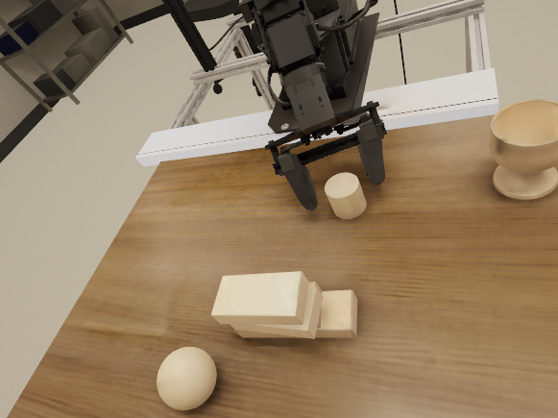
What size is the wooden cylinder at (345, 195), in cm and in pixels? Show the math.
Physical size ≈ 4.1 cm
Endpoints: (336, 173), (355, 216)
Apparent size = √((355 − 336)² + (216 − 173)²) = 47 px
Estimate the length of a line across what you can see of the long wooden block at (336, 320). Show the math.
Physical size ≈ 3.3 cm
Endpoints: (336, 290), (336, 338)
Apparent size = 338 − 290 = 48 px
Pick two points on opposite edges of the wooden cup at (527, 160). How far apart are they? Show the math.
Physical size ≈ 7.1 cm
Endpoints: (521, 200), (537, 98)
Apparent size = √((537 − 521)² + (200 − 98)²) = 103 px
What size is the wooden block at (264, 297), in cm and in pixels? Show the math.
Physical size ≈ 6.2 cm
Endpoints: (216, 297), (306, 297)
Apparent size = 306 − 216 = 90 px
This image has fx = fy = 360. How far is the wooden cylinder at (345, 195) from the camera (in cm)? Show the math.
Depth = focal length × physical size / apparent size = 360 × 4.1 / 47 = 31.4 cm
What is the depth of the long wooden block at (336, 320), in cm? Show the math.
Depth = focal length × physical size / apparent size = 360 × 3.3 / 48 = 24.8 cm
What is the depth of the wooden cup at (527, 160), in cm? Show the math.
Depth = focal length × physical size / apparent size = 360 × 7.1 / 103 = 24.8 cm
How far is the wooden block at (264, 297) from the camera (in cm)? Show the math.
Depth = focal length × physical size / apparent size = 360 × 6.2 / 90 = 24.8 cm
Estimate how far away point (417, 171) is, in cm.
32.3
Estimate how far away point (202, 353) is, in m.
0.26
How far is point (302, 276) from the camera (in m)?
0.23
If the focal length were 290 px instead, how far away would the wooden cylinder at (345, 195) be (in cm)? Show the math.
Depth = focal length × physical size / apparent size = 290 × 4.1 / 47 = 25.3 cm
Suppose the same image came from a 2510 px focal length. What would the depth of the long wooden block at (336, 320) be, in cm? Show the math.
Depth = focal length × physical size / apparent size = 2510 × 3.3 / 48 = 172.6 cm
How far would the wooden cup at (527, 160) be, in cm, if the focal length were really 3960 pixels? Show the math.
Depth = focal length × physical size / apparent size = 3960 × 7.1 / 103 = 273.0 cm
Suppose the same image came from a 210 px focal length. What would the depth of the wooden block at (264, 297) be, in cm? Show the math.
Depth = focal length × physical size / apparent size = 210 × 6.2 / 90 = 14.5 cm
